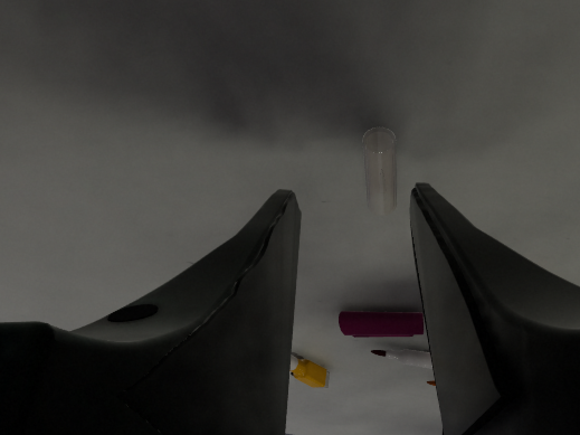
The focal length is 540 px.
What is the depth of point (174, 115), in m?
0.155
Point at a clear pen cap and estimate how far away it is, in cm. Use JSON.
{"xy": [383, 144], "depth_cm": 14.7}
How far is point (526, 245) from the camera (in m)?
0.204
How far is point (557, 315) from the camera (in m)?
0.062
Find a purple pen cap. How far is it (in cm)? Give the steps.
Location: (405, 324)
Edge pixels: (338, 324), (423, 324)
Size in pixels = 423 - 338 = 85 px
True size ~ 4.3 cm
Distance from the camera = focal length * true size / size in pixels = 540 * 4.3 / 85 = 27.3 cm
